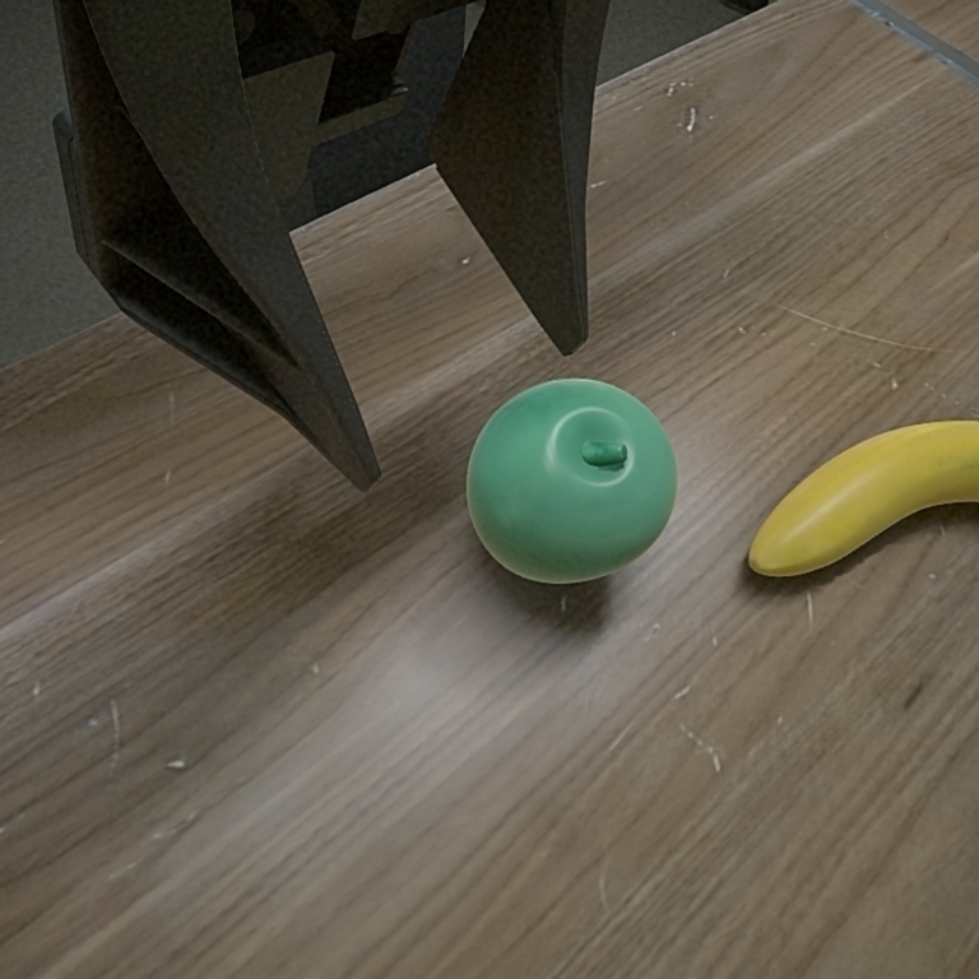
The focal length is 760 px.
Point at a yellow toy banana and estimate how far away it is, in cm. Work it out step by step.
Pixel: (898, 469)
Endpoints: (846, 451), (880, 532)
Size in the image = sqrt((880 - 846)^2 + (532 - 451)^2) = 88 px
Actual size ≈ 3.5 cm
Depth = focal length * actual size / size in the image = 760 * 3.5 / 88 = 30.2 cm
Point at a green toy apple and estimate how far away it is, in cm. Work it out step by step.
Pixel: (530, 486)
Endpoints: (466, 481), (677, 481)
Size in the image = 677 - 466 = 211 px
Actual size ≈ 6.8 cm
Depth = focal length * actual size / size in the image = 760 * 6.8 / 211 = 24.5 cm
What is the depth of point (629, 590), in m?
0.294
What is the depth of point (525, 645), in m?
0.280
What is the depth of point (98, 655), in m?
0.266
